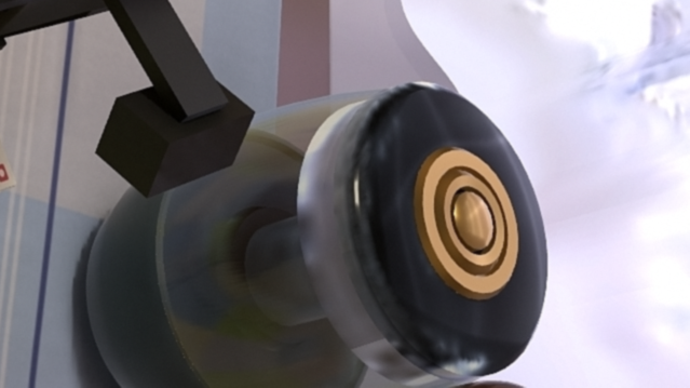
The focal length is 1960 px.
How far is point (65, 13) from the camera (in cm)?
65.2
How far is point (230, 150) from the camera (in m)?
0.627
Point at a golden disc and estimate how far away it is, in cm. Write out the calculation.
Position in the image: (458, 223)
Edges: (440, 148), (490, 297)
Span in pixels = √((490 − 440)² + (297 − 148)²) = 157 px
Physical span ≈ 5.7 cm
Depth = focal length × physical span ÷ span in pixels = 1960 × 5.7 ÷ 157 = 71.2 cm
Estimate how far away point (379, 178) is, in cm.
70.5
